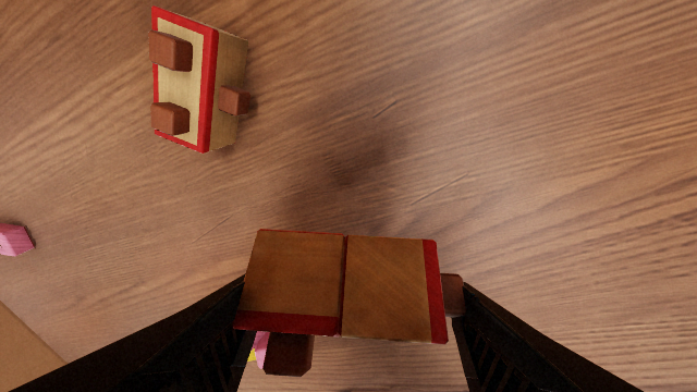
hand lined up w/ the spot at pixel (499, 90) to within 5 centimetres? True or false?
False
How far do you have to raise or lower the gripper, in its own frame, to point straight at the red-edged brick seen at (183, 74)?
The gripper's vertical error to the red-edged brick seen at (183, 74), expressed in its own frame, is 7.8 centimetres up.
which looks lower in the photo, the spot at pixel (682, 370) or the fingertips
The spot at pixel (682, 370) is lower in the photo.
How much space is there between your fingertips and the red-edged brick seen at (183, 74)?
From the fingertips, the distance to the red-edged brick seen at (183, 74) comes to 13.3 centimetres.
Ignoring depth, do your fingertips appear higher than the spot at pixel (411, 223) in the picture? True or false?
False.
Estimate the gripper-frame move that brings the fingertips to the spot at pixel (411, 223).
The hand-frame displacement from the fingertips to the spot at pixel (411, 223) is 3.6 centimetres right, 1.4 centimetres down and 7.4 centimetres forward.
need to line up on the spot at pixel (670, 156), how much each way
Depth aside, aligning with the spot at pixel (670, 156) needs a move of 16.1 centimetres right and 4.0 centimetres up.
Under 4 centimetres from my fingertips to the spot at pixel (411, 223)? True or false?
False
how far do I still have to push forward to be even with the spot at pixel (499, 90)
To be level with the spot at pixel (499, 90), the gripper must still advance 7.0 centimetres.
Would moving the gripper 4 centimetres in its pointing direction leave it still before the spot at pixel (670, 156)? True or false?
True
